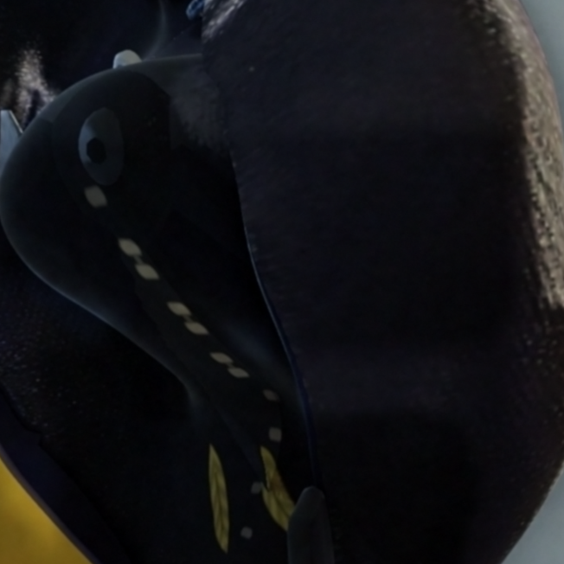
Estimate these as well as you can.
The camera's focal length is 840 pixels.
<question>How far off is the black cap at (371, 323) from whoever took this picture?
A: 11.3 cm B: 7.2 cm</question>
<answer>A</answer>
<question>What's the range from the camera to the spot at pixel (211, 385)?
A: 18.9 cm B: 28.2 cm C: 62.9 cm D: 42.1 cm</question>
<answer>A</answer>
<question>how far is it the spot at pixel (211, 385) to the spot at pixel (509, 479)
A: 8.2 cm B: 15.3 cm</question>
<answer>A</answer>
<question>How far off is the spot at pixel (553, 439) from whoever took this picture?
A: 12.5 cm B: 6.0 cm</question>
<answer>A</answer>
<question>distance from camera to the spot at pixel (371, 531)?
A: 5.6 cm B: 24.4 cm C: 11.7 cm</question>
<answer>C</answer>
